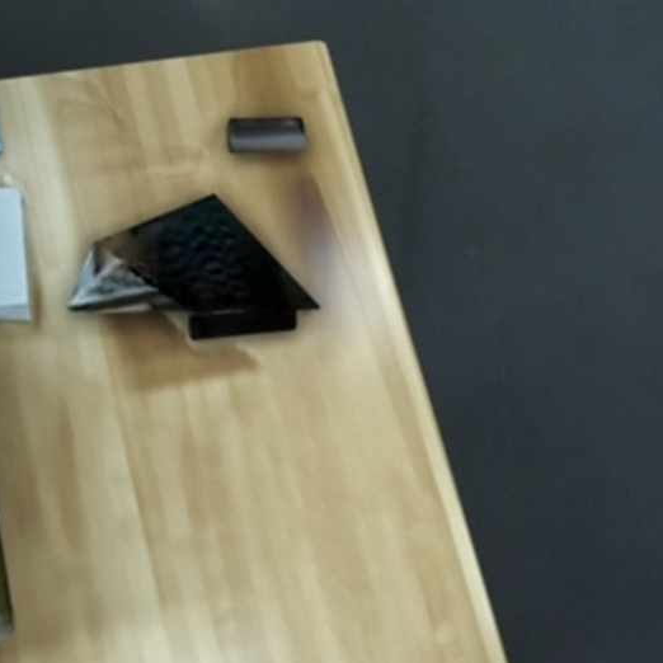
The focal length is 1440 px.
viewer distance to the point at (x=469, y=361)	2.79 m
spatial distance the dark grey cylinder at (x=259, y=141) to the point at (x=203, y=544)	0.50 m
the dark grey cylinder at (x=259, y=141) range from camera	1.76 m
